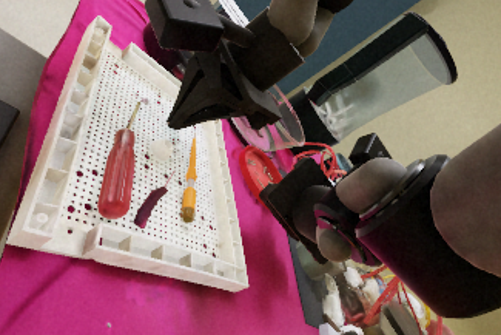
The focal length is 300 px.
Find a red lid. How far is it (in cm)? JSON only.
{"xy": [261, 158], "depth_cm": 48.4}
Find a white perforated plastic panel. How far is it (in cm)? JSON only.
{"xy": [179, 258], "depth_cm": 23.0}
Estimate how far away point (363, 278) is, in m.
0.469
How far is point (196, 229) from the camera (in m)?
0.265
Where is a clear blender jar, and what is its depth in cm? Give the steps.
Location: (376, 67)
Endpoints: (351, 55), (384, 114)
Size in the image = √((384 - 351)² + (114 - 55)²) = 68 px
True size ≈ 13.9 cm
Depth = focal length · true size / size in the image = 300 · 13.9 / 68 = 61.3 cm
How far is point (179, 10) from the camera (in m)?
0.184
